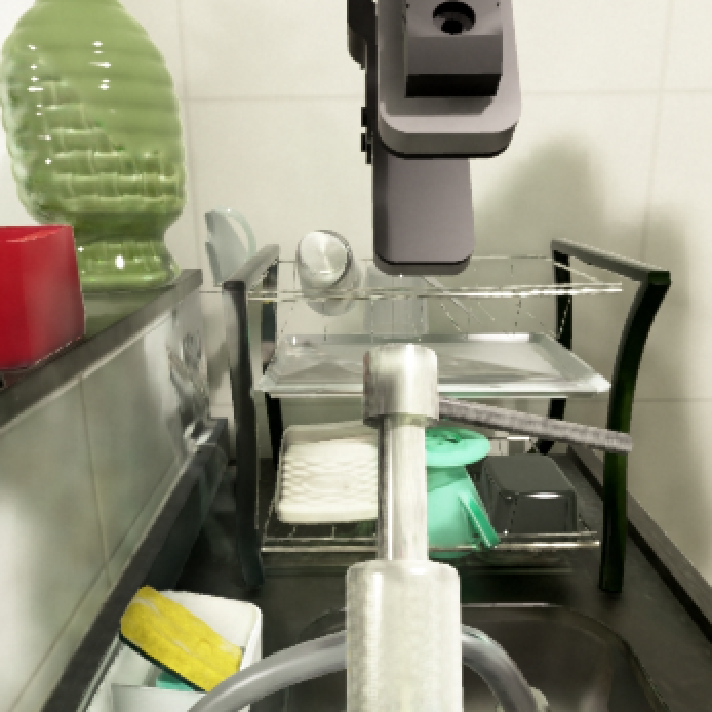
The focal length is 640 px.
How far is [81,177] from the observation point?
67.1 centimetres

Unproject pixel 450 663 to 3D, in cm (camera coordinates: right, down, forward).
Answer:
(1.3, 4.3, 8.9)

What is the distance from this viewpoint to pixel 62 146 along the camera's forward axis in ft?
2.17

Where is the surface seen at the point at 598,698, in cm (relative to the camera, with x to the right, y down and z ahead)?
(24.4, 34.7, 64.2)

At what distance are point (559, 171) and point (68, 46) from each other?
62.7 cm

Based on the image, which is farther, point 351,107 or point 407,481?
point 351,107

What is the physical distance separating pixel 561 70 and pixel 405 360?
887 mm

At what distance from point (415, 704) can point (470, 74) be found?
3.52 inches

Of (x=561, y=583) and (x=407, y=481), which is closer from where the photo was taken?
(x=407, y=481)

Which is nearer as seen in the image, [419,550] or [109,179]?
[419,550]

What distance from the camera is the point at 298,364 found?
0.78 m

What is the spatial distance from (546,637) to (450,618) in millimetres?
656

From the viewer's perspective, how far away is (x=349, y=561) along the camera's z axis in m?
0.73

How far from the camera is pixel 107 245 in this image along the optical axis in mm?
726

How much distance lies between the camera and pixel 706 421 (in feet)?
3.27

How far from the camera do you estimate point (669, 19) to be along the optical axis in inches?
33.23

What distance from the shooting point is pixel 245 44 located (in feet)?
2.79
